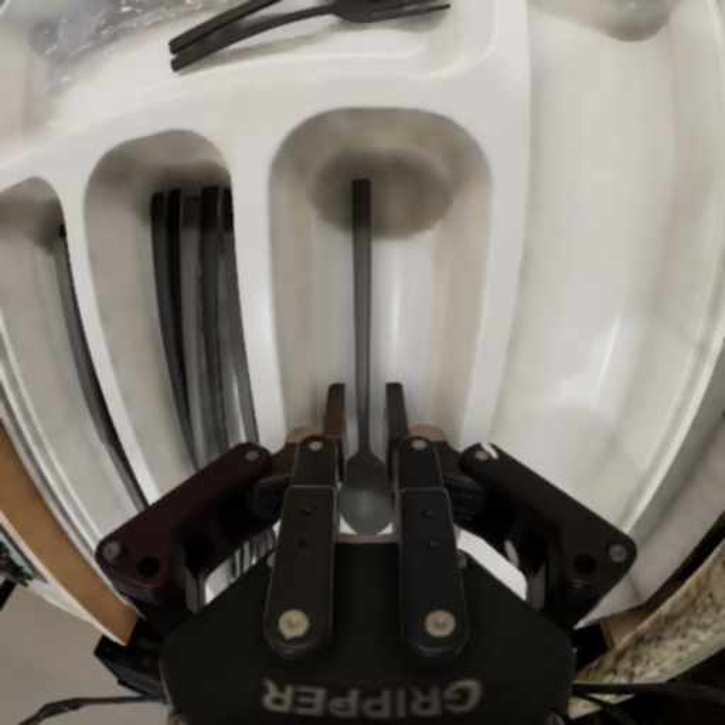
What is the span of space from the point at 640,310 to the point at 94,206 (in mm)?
205

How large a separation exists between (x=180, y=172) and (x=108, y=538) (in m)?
0.118

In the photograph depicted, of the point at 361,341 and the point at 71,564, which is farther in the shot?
the point at 71,564

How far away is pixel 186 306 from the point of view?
124 mm

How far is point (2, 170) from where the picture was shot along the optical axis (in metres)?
0.072

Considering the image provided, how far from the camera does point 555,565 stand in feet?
0.211

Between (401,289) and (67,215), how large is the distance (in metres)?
0.121

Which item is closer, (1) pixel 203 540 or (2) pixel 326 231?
(1) pixel 203 540

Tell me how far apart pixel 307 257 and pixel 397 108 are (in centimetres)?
5.4

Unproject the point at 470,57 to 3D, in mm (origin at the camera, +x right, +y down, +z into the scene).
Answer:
(28, -80, 68)

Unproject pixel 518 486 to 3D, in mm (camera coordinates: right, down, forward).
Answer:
(41, 32, 85)

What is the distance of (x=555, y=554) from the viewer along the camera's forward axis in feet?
0.219

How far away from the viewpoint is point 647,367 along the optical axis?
11.6 centimetres

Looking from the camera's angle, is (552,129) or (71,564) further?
(71,564)

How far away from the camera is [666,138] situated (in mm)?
84

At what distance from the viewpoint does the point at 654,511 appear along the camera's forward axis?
189mm

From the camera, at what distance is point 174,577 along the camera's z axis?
6.1 centimetres

